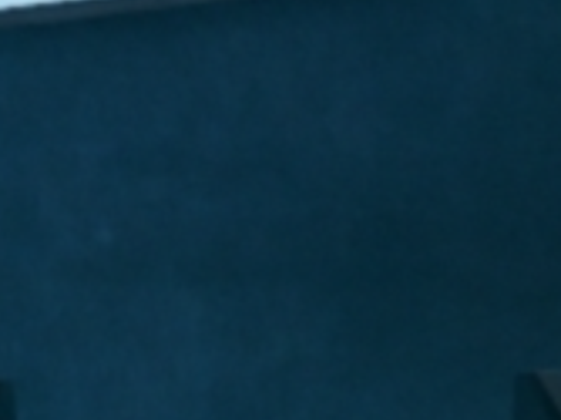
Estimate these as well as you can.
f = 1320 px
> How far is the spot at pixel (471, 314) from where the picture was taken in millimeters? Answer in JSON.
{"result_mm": 302}
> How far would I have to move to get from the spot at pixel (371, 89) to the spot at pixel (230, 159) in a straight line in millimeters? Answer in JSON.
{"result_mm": 35}
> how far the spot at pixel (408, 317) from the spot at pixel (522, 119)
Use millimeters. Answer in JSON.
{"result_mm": 52}
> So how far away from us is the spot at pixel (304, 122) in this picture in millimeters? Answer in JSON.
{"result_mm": 292}
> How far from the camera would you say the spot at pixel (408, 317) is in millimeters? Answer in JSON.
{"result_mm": 302}
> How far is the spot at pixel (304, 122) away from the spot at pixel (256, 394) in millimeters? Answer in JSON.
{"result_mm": 64}
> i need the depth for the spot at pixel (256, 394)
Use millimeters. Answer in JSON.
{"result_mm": 307}
